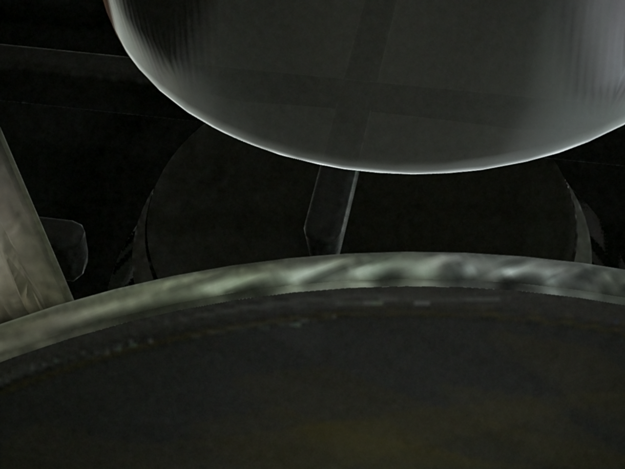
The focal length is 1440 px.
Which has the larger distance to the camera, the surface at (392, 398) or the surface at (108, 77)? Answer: The surface at (108, 77).
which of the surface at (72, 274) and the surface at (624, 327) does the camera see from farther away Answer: The surface at (72, 274).
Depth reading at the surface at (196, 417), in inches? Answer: 6.4 in.
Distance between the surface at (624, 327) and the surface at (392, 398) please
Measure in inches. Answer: 1.1 in.
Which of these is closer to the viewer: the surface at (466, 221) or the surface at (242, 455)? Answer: The surface at (242, 455).
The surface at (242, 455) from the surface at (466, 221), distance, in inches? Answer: 6.8 in.
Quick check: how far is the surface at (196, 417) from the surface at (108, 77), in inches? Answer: 6.6 in.
